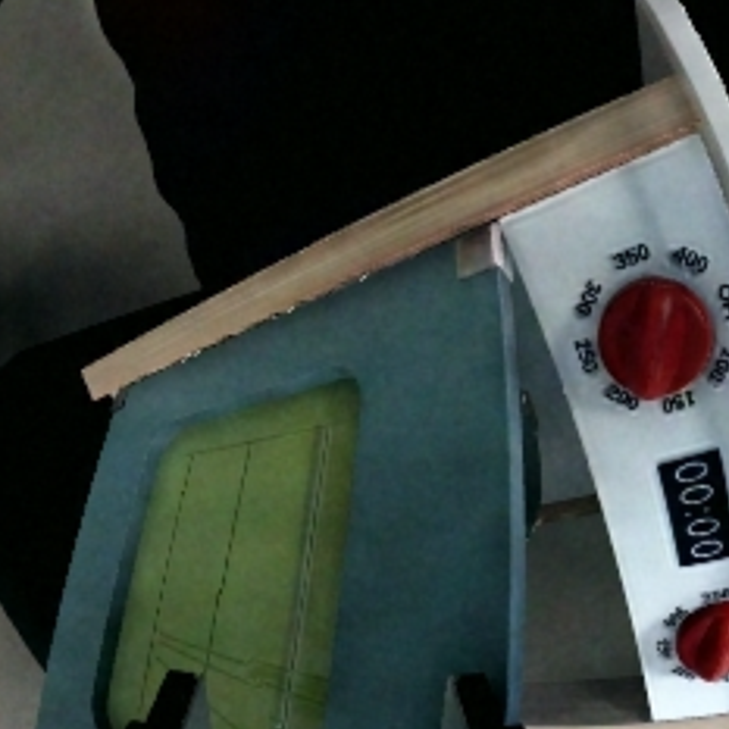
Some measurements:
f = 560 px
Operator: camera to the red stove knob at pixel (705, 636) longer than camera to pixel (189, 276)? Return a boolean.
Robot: False
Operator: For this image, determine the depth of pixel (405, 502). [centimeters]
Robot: Looks like 15.8cm.
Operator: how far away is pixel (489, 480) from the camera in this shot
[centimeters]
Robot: Its depth is about 14.4cm.
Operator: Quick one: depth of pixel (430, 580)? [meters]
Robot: Estimated at 0.141m.
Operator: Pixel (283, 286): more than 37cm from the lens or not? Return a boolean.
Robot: False
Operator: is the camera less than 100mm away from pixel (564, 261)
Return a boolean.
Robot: False
